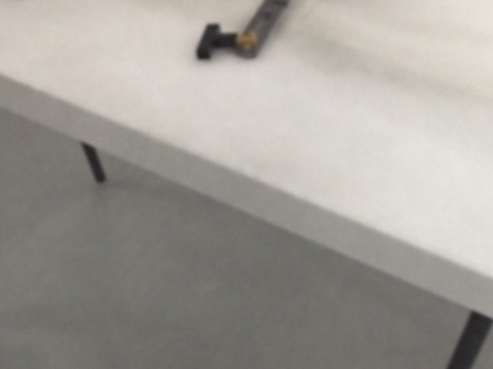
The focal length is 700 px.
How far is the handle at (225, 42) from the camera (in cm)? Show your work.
Actual size: about 4.9 cm
Edges: (198, 42), (256, 42)
Size in the image = 256 - 198 = 58 px
Distance from the camera = focal length * actual size / size in the image = 700 * 4.9 / 58 = 59.1 cm
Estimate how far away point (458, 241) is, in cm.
46.9
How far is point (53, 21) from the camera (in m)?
0.623
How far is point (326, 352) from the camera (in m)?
1.314
